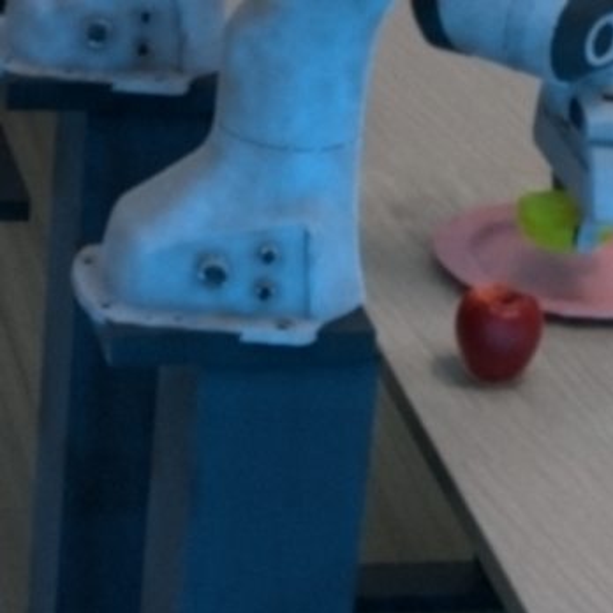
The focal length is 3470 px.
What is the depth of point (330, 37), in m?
2.526
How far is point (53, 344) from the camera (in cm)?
322.5
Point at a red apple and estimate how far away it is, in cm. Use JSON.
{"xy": [508, 323], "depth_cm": 286.4}
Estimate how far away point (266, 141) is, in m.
2.567
